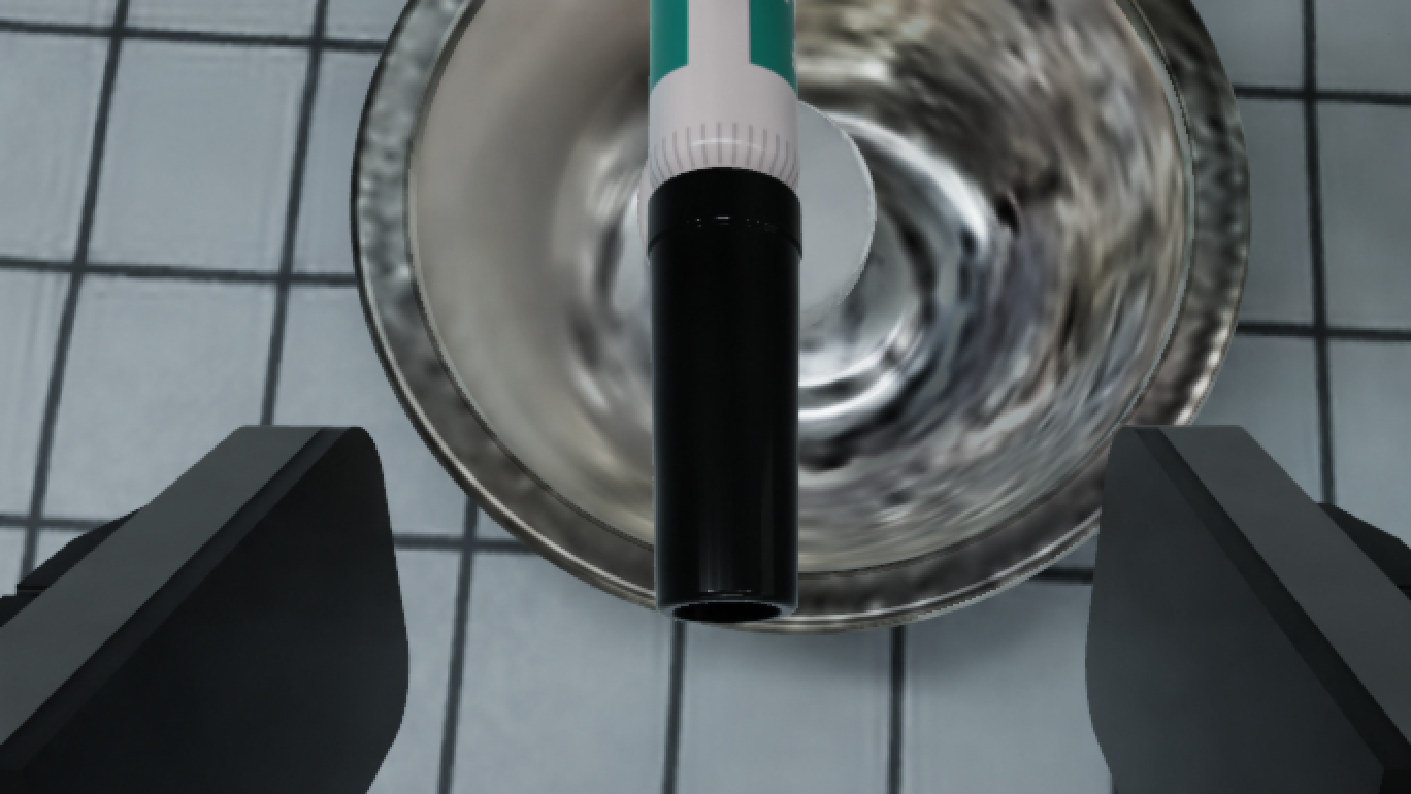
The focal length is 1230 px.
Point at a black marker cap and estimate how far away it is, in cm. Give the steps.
Location: (747, 500)
Edge pixels: (724, 167), (724, 622)
Span in pixels = 622 - 167 = 455 px
Actual span ~ 4.5 cm
Depth = focal length * actual span / span in pixels = 1230 * 4.5 / 455 = 12.2 cm
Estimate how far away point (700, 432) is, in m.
0.116
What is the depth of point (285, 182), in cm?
23.0
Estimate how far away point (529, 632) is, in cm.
21.5
